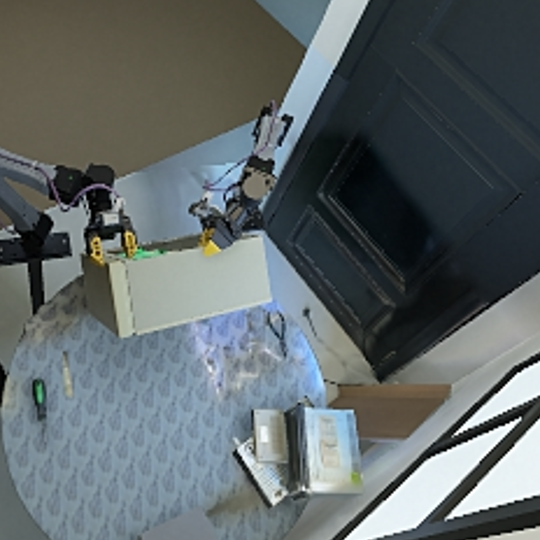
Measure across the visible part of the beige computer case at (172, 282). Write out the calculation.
Actual span ~ 48.6 cm
Edge pixels: (86, 297), (267, 267)
Apparent span = sqrt((267 - 86)**2 + (297 - 267)**2) = 183 px
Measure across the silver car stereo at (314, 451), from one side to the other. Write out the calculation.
Actual span ~ 16.9 cm
Edge pixels: (289, 453), (358, 449)
Apparent span = sqrt((358 - 289)**2 + (453 - 449)**2) = 69 px
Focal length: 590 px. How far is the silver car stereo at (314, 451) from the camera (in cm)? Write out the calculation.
Distance from the camera = focal length * actual span / apparent span = 590 * 16.9 / 69 = 144.5 cm
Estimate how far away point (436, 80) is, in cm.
171.5
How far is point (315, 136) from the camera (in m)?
2.212
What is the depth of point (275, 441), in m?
1.478
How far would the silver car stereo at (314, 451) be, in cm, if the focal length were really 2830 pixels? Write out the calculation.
Distance from the camera = focal length * actual span / apparent span = 2830 * 16.9 / 69 = 693.1 cm
